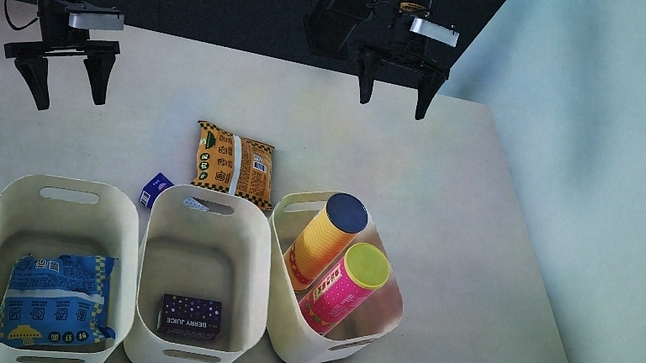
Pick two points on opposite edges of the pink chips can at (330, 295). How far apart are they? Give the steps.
Real size ≈ 6.5 cm
Opposite edges: (318, 282), (349, 314)
Apparent size = √((349 - 318)² + (314 - 282)²) = 45 px
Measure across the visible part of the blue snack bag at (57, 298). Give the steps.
Real size ≈ 12.1 cm
Opposite edges: (57, 345), (58, 258)
Apparent size = √((58 - 57)² + (345 - 258)²) = 87 px
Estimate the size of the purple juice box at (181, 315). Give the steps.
Real size ≈ 9.1 cm
Opposite edges: (158, 312), (221, 321)
Apparent size = √((221 - 158)² + (321 - 312)²) = 64 px
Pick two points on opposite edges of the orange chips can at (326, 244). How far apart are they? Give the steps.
Real size ≈ 6.4 cm
Opposite edges: (306, 226), (338, 255)
Apparent size = √((338 - 306)² + (255 - 226)²) = 43 px
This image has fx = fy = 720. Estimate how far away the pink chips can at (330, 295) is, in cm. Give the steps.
Depth = focal length · real size / apparent size = 720 · 6.5 / 45 = 104.0 cm
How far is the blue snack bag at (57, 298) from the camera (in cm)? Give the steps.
Depth = focal length · real size / apparent size = 720 · 12.1 / 87 = 100.1 cm
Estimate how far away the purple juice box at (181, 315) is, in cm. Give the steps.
Depth = focal length · real size / apparent size = 720 · 9.1 / 64 = 102.4 cm
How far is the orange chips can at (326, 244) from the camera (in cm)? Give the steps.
Depth = focal length · real size / apparent size = 720 · 6.4 / 43 = 107.2 cm
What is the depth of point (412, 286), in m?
1.30
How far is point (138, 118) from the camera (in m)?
1.24
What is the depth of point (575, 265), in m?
1.37
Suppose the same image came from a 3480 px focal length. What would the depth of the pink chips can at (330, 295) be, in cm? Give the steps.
Depth = focal length · real size / apparent size = 3480 · 6.5 / 45 = 502.7 cm
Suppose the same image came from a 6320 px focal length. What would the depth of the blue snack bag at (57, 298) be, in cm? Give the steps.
Depth = focal length · real size / apparent size = 6320 · 12.1 / 87 = 879.0 cm
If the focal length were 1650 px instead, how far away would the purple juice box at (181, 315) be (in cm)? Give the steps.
Depth = focal length · real size / apparent size = 1650 · 9.1 / 64 = 234.6 cm
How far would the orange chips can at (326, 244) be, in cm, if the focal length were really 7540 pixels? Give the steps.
Depth = focal length · real size / apparent size = 7540 · 6.4 / 43 = 1122.2 cm
